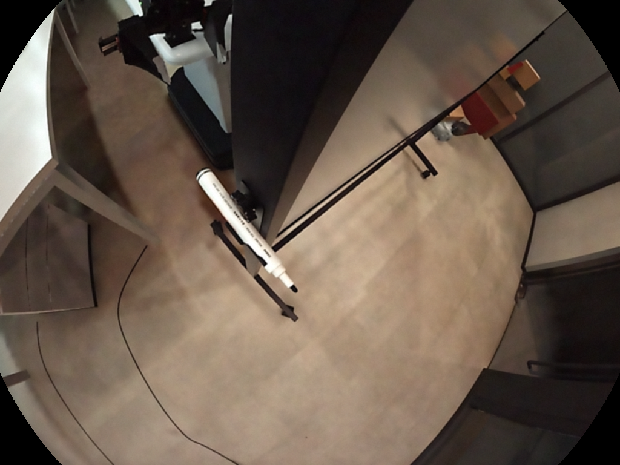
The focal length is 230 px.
pixel column 422, row 244 depth beyond the whiteboard pen at column 262, row 250 - 108.9cm
pixel column 466, row 373/the long black panel at column 290, row 80 closer to camera - The long black panel at column 290, row 80
pixel column 430, row 176 depth - 142.2cm
pixel column 442, row 353 depth from viewpoint - 116.4cm
lens-to-pixel column 128, row 297 distance - 80.0cm
line length the whiteboard pen at column 262, row 250 to pixel column 347, row 244 - 98.0cm
estimated depth of pixel column 397, row 206 - 127.8cm
pixel column 347, row 244 depth (from camera) - 113.8cm
